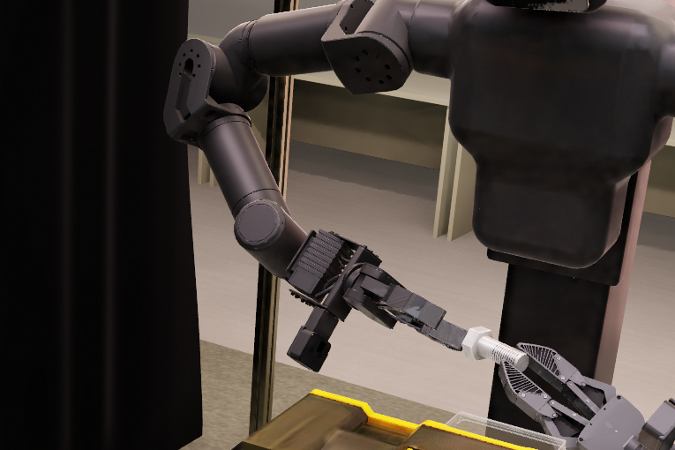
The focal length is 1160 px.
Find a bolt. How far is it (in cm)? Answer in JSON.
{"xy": [498, 351], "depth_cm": 131.6}
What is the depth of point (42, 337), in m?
2.448
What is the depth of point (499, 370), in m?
1.315
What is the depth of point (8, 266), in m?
2.317
